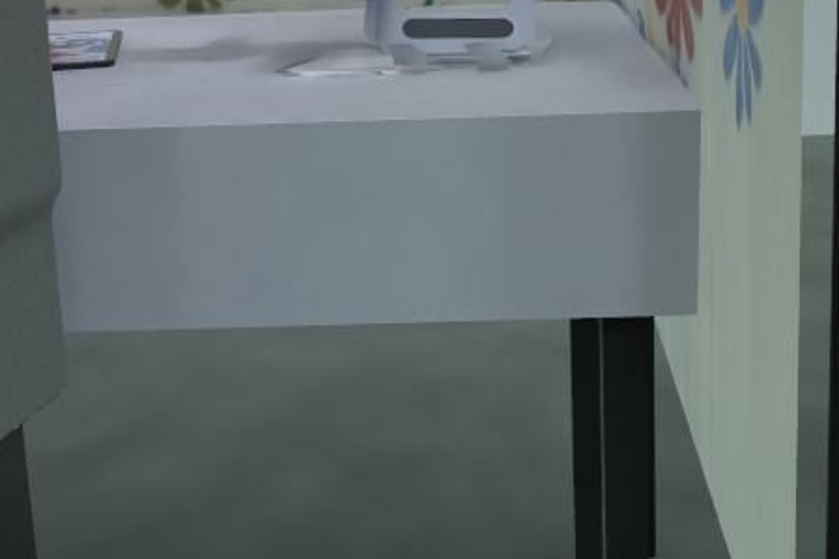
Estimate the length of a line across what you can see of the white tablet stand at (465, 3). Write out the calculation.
Actual size ~ 15.1 cm
Endpoints: (366, 6), (534, 2)
Apparent size = sqrt((534 - 366)**2 + (6 - 2)**2) = 168 px
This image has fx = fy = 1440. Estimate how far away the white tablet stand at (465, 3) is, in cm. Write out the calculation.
Distance = focal length * actual size / apparent size = 1440 * 15.1 / 168 = 129.4 cm
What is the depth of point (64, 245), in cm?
109.2
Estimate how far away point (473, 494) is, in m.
2.067
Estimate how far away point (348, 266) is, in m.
1.091
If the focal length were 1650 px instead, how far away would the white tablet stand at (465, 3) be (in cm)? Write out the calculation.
Distance = focal length * actual size / apparent size = 1650 * 15.1 / 168 = 148.3 cm
